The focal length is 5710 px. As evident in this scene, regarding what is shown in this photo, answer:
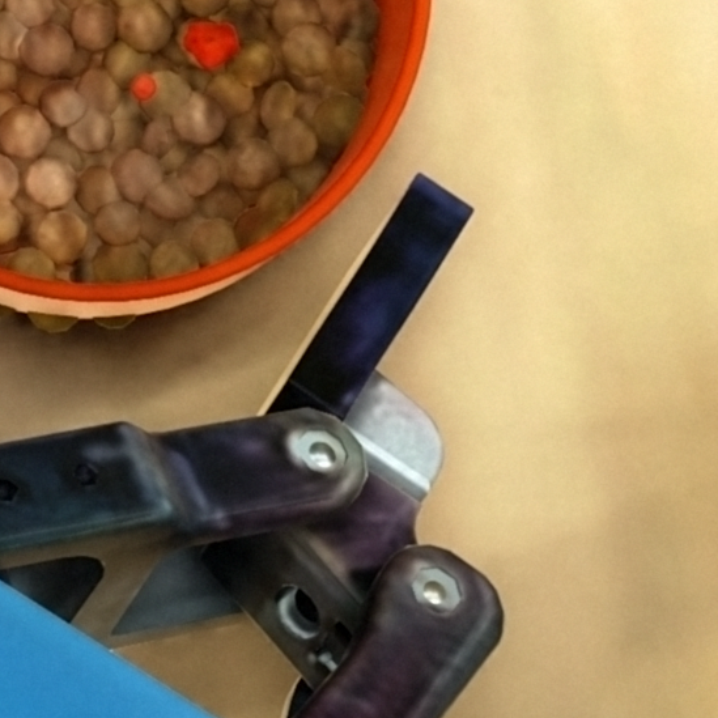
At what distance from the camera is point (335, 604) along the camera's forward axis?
0.595m

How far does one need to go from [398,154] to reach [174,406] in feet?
0.127

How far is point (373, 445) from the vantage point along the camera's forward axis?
0.606 metres

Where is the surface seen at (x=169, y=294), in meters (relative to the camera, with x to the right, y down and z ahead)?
(-0.020, -0.007, 0.617)

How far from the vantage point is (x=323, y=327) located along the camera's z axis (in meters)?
0.608

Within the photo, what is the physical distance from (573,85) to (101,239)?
5.8cm

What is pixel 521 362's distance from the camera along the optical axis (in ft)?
2.152

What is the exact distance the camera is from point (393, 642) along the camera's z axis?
23.02 inches

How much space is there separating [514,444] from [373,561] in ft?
0.202

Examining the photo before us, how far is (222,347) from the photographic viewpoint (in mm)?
653

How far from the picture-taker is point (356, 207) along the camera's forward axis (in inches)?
25.82

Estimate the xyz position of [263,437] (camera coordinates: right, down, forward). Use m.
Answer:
(-0.010, 0.008, 0.593)

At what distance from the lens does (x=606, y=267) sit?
658mm

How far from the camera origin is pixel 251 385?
653 millimetres

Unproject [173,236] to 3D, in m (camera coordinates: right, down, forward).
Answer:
(-0.021, -0.014, 0.648)
